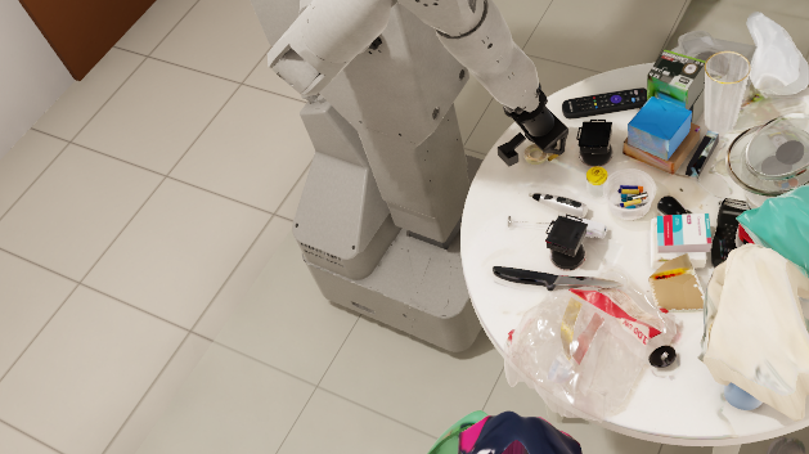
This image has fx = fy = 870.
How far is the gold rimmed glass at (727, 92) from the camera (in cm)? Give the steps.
True size: about 16.6 cm
Opposite edges: (727, 51), (727, 130)
Size in pixels = 130 - 51 = 79 px
Depth = focal length * true size / size in pixels = 870 * 16.6 / 79 = 182.8 cm
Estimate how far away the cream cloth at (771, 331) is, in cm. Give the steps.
True size: about 22.2 cm
Opposite edges: (743, 389), (803, 267)
Size in pixels = sqrt((803 - 743)^2 + (389 - 267)^2) = 136 px
Depth = focal length * true size / size in pixels = 870 * 22.2 / 136 = 142.0 cm
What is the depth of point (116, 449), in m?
2.392
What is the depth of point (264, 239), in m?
2.742
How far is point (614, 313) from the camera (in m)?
1.562
